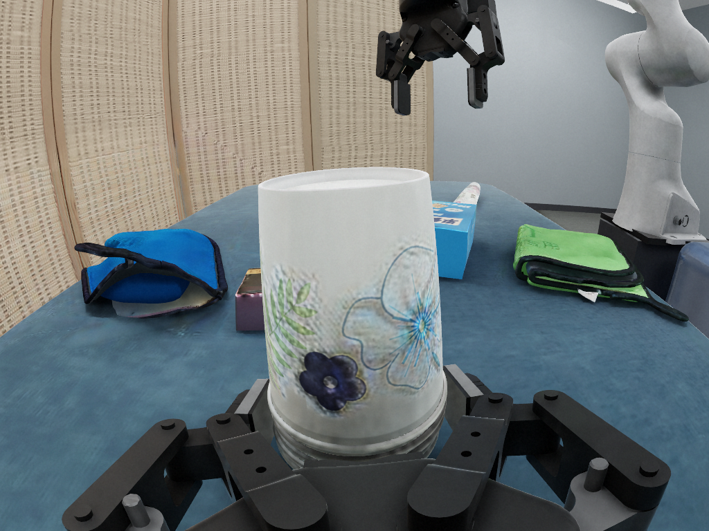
Input: Hey, is the blue cloth seen at x=181, y=281 within 140 millimeters of your fingertips right now? Return a boolean.
Output: false
Input: Tell me which way, left or right, the TCP should go for the green cloth seen at x=586, y=257. Use a full sentence.
Output: Relative to the end effector, the green cloth seen at x=586, y=257 falls on the right.
Input: In the wrist cam view, is the green cloth seen at x=586, y=257 up or down from where the gripper points, and by how much? Use millimetres. Use a full sentence.
Output: Looking through the wrist camera, the vertical separation between the gripper's forward line and the green cloth seen at x=586, y=257 is 56 millimeters up.
Input: How much approach distance remains between the fingertips and the green cloth seen at x=586, y=257? Use millimetres. Use a full sentence.
Output: In the pointing direction, the distance still to close between the jaws and the green cloth seen at x=586, y=257 is 151 millimeters.
